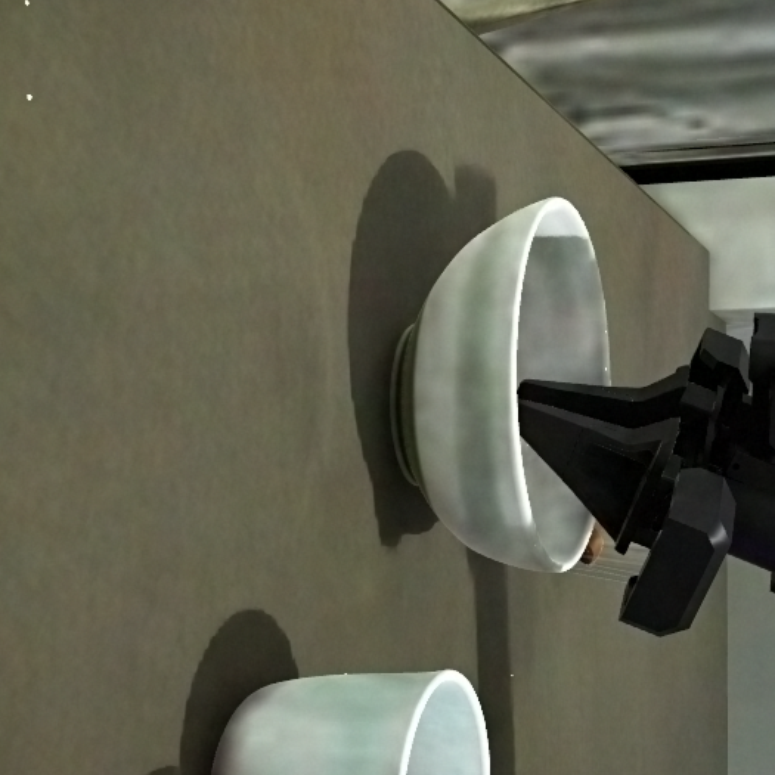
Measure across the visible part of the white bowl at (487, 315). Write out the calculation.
True size ≈ 14.6 cm
Edge pixels: (480, 553), (520, 209)
Apparent size = √((520 − 480)² + (553 − 209)²) = 346 px
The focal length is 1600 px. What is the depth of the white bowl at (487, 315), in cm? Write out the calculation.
Depth = focal length × true size / apparent size = 1600 × 14.6 / 346 = 67.5 cm
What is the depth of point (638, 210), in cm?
119.0
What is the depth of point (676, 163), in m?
1.506
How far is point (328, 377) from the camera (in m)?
0.639
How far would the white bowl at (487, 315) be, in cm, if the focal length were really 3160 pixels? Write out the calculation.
Depth = focal length × true size / apparent size = 3160 × 14.6 / 346 = 133.3 cm
